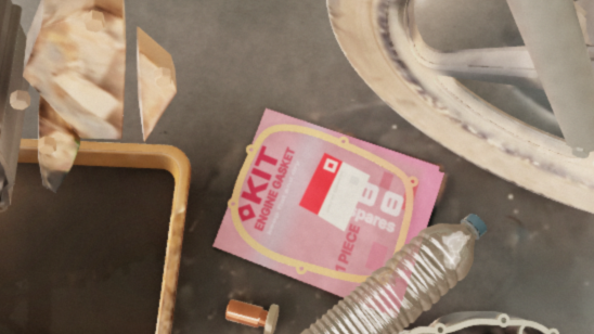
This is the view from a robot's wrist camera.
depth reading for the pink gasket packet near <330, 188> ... 31.8 in
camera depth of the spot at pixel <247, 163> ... 32.0 in
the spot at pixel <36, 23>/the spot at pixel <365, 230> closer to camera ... the spot at pixel <36, 23>
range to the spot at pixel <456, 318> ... 27.9 in
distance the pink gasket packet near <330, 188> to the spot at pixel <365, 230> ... 3.0 in
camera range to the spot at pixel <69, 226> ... 29.6 in
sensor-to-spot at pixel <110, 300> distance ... 28.8 in
